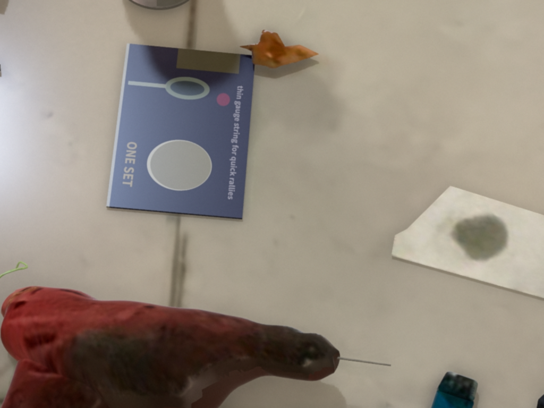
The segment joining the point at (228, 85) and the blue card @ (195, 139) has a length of 51 mm.
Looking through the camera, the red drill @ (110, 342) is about 908 mm away.
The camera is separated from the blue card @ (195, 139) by 1039 mm.
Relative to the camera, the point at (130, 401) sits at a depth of 908 mm.
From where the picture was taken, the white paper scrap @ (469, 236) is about 1026 mm away.
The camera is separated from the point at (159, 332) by 915 mm.
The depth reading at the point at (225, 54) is 1071 mm.
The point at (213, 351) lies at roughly 915 mm from the camera.
